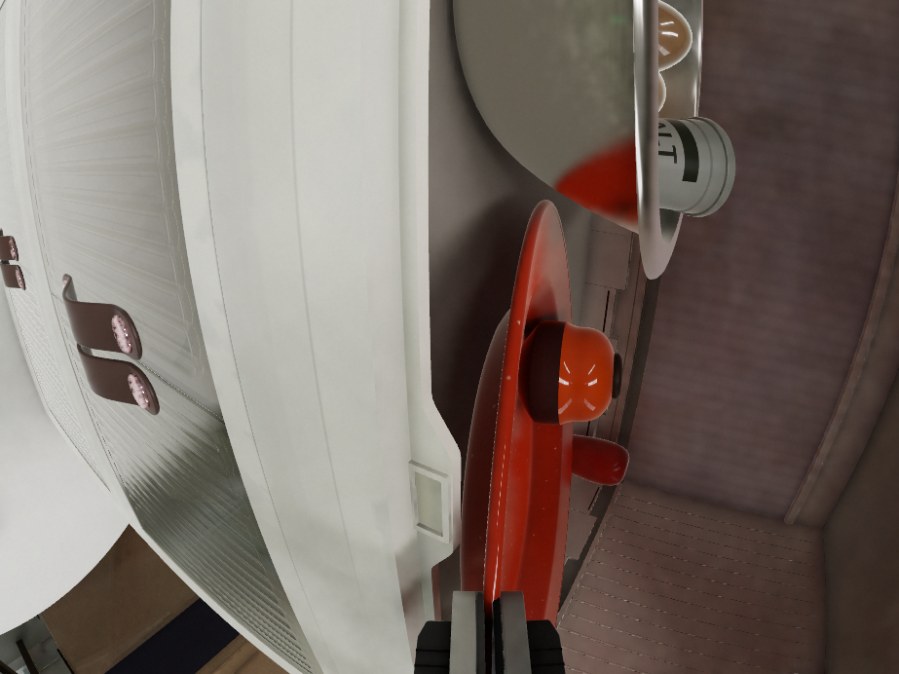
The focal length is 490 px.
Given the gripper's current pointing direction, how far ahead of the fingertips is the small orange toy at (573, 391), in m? 0.13 meters
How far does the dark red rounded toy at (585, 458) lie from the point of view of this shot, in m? 0.37 meters
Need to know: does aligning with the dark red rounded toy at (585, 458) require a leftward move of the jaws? no
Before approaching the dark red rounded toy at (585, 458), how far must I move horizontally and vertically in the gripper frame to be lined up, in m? right by 0.09 meters; down by 0.13 meters
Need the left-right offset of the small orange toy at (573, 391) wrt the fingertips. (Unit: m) right by 0.04 meters
